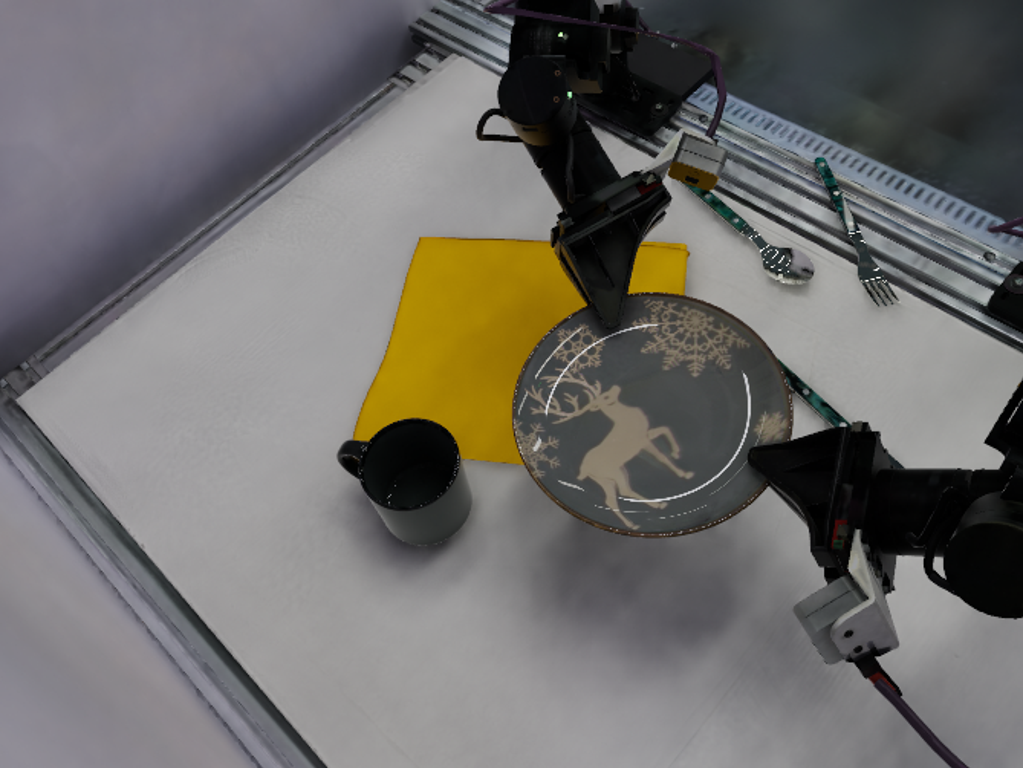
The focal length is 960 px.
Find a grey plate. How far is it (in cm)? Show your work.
Position in the image: (659, 418)
Endpoints: (512, 415), (793, 415)
Apparent span = 793 - 512 = 281 px
Real span ≈ 21.7 cm
Distance = focal length × real span / apparent span = 960 × 21.7 / 281 = 74.1 cm
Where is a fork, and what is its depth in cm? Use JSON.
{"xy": [831, 185], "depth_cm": 104.2}
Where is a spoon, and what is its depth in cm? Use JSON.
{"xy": [785, 260], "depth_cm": 100.5}
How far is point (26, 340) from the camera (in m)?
1.158
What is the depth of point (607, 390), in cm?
78.1
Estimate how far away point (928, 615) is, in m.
0.784
